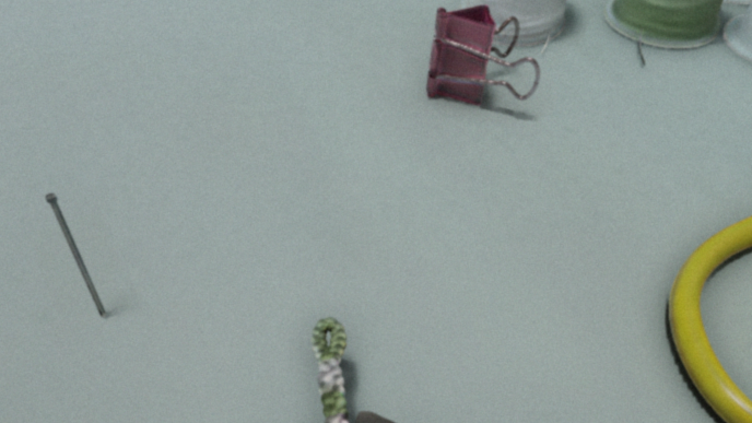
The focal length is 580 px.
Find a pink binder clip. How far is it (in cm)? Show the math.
Location: (472, 24)
Opposite edges: (479, 105), (491, 18)
Apparent size = √((491 - 479)² + (105 - 18)²) = 88 px
Actual size ≈ 3.3 cm
Depth = focal length · actual size / apparent size = 580 · 3.3 / 88 = 21.8 cm
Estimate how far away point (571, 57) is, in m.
0.250
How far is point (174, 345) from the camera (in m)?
0.156
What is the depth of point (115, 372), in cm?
15.1
